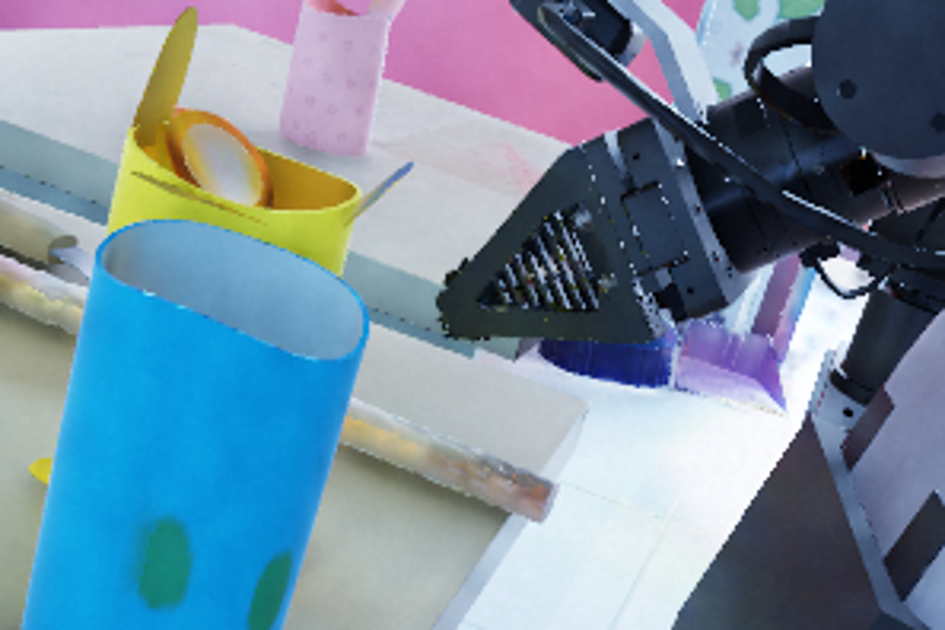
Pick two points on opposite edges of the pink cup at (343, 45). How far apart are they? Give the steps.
True size ≈ 6.3 cm
Edge pixels: (296, 32), (384, 58)
Size in the image = √((384 − 296)² + (58 − 32)²) = 92 px
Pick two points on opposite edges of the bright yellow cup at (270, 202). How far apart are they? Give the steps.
True size ≈ 7.1 cm
Edge pixels: (136, 113), (346, 252)
Size in the image = √((346 − 136)² + (252 − 113)²) = 252 px
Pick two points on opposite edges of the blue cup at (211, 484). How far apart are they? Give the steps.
True size ≈ 6.5 cm
Edge pixels: (54, 452), (317, 507)
Size in the image = √((317 − 54)² + (507 − 452)²) = 269 px
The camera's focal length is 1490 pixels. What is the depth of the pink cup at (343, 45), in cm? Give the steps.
Distance from the camera = focal length × true size / size in the image = 1490 × 6.3 / 92 = 102.0 cm
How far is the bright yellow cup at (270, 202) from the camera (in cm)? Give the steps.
Distance from the camera = focal length × true size / size in the image = 1490 × 7.1 / 252 = 42.0 cm
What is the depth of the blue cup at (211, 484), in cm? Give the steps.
Distance from the camera = focal length × true size / size in the image = 1490 × 6.5 / 269 = 36.0 cm
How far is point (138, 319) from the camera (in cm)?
33.8
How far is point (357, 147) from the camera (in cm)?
107.0
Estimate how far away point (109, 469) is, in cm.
35.2
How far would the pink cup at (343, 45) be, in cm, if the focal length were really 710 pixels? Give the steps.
Distance from the camera = focal length × true size / size in the image = 710 × 6.3 / 92 = 48.6 cm
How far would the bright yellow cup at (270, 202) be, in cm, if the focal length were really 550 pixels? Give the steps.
Distance from the camera = focal length × true size / size in the image = 550 × 7.1 / 252 = 15.5 cm
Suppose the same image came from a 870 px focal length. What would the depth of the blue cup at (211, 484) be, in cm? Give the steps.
Distance from the camera = focal length × true size / size in the image = 870 × 6.5 / 269 = 21.0 cm
